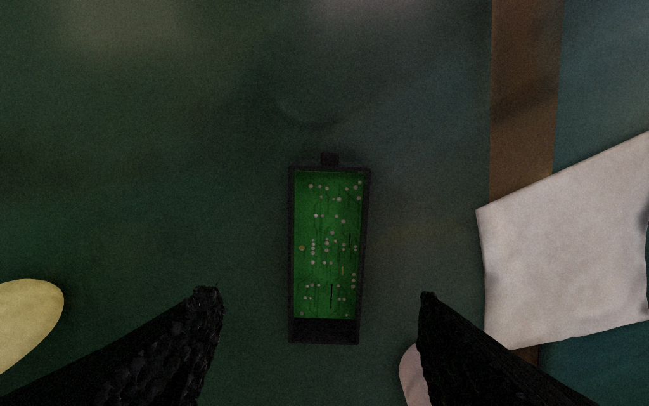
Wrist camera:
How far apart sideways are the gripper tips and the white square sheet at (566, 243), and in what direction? Right by 16.2 centimeters
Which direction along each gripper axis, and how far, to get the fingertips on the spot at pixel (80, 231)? Left by 16.7 centimeters / down by 2.8 centimeters / forward by 9.1 centimeters
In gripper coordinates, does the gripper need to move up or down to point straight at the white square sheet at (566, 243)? Down
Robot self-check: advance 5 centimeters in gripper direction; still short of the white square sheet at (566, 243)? Yep
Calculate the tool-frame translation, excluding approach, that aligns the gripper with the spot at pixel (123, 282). Left by 14.3 centimeters / down by 6.5 centimeters
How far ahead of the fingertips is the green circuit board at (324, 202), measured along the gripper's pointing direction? 6.3 centimeters
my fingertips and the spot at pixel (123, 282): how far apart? 17.8 centimeters
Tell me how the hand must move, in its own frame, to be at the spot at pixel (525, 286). Right by 14.0 centimeters / down by 6.4 centimeters / forward by 8.3 centimeters
